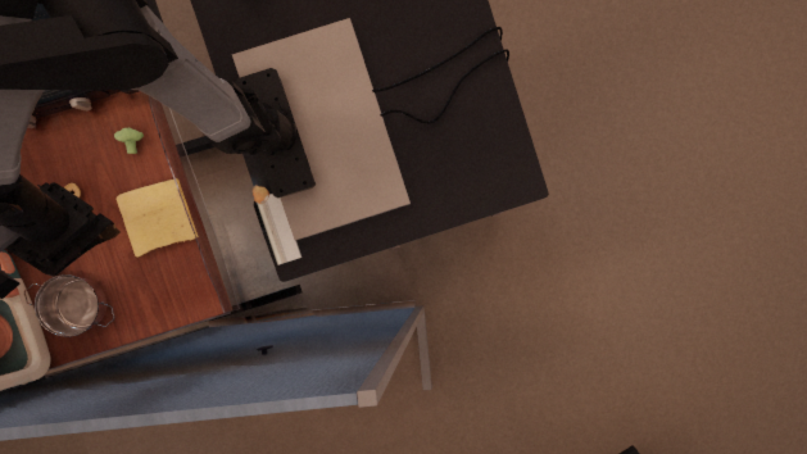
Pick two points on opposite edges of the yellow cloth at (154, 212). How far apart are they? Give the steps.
Real span ≈ 10.2 cm
Edge pixels: (146, 186), (166, 246)
Span in the image = √((166 - 146)² + (246 - 186)²) = 63 px
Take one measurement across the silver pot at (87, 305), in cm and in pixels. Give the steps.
Real span ≈ 9.8 cm
Edge pixels: (60, 275), (78, 334)
Span in the image = √((78 - 60)² + (334 - 275)²) = 62 px
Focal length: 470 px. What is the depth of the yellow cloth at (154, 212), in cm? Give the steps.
Depth = focal length × real span / span in the image = 470 × 10.2 / 63 = 76.1 cm
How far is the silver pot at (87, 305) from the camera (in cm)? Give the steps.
Depth = focal length × real span / span in the image = 470 × 9.8 / 62 = 74.3 cm
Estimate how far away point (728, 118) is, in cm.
151.7
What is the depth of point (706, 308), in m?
1.535
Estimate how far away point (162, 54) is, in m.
0.387
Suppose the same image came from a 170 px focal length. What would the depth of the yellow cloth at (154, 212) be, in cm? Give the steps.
Depth = focal length × real span / span in the image = 170 × 10.2 / 63 = 27.5 cm
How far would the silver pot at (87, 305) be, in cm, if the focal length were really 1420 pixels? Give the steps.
Depth = focal length × real span / span in the image = 1420 × 9.8 / 62 = 224.5 cm
